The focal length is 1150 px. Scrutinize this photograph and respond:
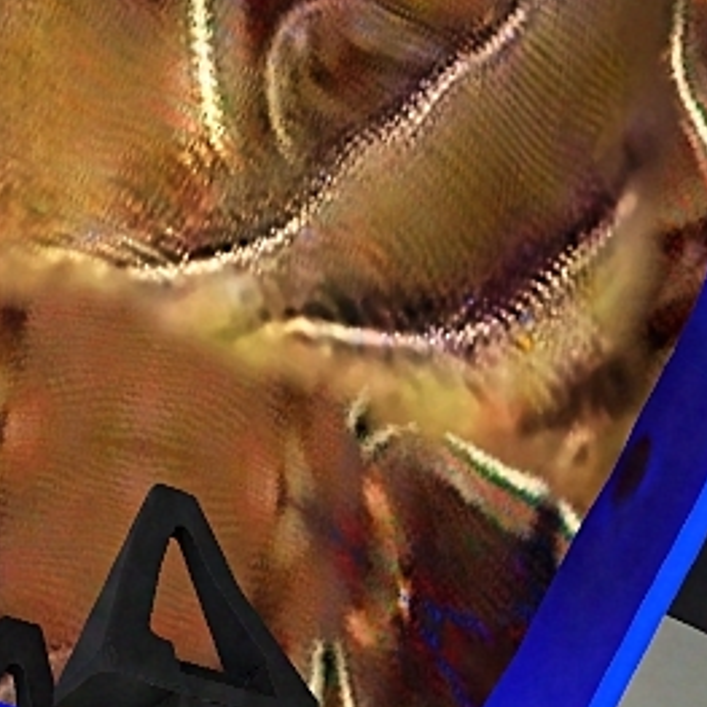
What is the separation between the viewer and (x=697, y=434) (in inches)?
22.48

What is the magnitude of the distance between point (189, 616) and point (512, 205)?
282 millimetres

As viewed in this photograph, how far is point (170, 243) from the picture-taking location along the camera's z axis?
62.3cm

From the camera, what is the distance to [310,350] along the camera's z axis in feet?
2.068

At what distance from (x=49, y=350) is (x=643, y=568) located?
326 mm

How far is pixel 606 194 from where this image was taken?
0.604m

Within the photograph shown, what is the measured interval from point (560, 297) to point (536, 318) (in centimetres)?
1.8

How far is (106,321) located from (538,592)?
27.7 centimetres

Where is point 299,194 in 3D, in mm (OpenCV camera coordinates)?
(-29, -85, 616)

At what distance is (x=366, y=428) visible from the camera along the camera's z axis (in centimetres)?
64.3

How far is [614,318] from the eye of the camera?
2.012 feet

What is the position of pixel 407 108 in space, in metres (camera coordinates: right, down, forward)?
(0.028, -0.130, 0.598)

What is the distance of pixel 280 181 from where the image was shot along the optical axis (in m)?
0.616

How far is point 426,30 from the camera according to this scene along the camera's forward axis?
590mm

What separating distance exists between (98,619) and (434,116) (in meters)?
0.361

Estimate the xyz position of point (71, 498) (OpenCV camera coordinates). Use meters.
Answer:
(-0.150, 0.074, 0.659)

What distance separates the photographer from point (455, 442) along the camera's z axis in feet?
2.091
